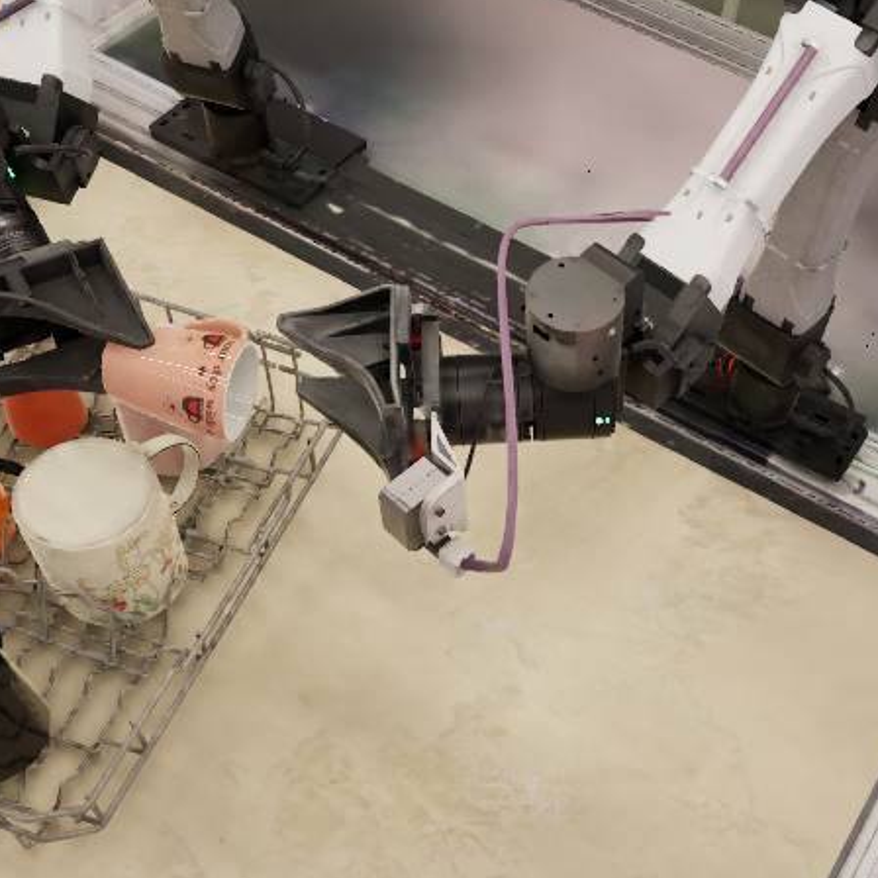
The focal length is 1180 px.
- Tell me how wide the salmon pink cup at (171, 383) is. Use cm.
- 10.4 centimeters
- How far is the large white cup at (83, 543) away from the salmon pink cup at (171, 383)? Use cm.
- 14.7 centimeters
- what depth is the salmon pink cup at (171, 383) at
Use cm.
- 77.1 centimeters
